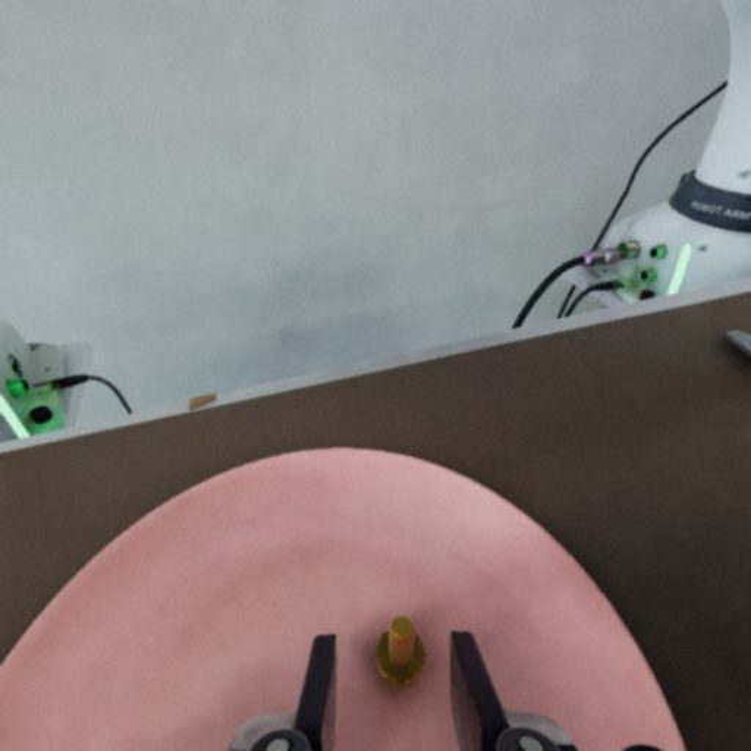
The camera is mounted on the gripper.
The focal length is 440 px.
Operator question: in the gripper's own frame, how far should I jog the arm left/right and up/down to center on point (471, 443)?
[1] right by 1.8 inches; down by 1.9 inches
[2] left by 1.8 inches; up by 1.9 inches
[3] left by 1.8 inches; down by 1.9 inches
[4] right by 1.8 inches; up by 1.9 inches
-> [4]
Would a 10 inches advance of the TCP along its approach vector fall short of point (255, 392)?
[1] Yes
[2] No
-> [2]
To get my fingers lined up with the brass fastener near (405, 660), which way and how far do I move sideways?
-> Right by 0.2 inches.
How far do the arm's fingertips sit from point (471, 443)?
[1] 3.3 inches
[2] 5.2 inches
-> [2]
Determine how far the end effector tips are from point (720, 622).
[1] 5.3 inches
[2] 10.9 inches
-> [1]
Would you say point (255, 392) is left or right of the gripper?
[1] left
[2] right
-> [1]
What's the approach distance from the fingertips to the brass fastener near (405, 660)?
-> 0.7 inches.
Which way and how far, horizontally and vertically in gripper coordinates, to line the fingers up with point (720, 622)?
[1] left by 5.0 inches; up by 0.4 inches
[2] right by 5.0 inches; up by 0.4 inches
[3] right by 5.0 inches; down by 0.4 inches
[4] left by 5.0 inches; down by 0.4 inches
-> [3]
